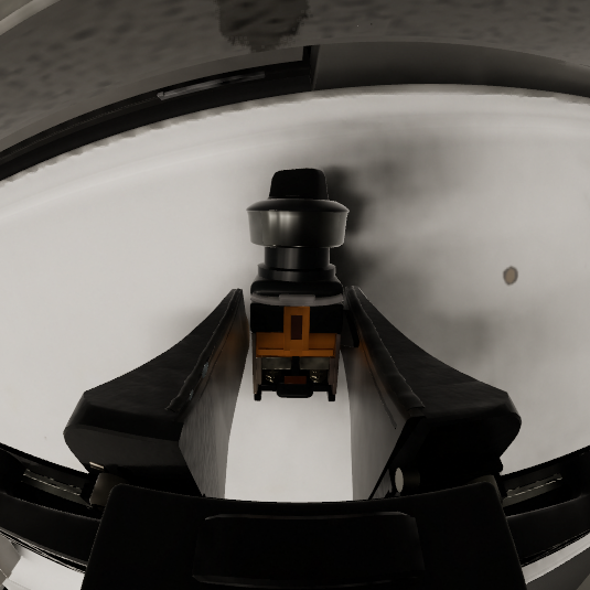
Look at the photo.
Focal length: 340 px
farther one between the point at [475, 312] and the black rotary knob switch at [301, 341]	point at [475, 312]
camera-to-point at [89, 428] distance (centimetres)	4
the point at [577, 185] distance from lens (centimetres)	12
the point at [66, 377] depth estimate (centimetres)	14
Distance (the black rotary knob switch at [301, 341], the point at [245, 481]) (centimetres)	10
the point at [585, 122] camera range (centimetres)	11
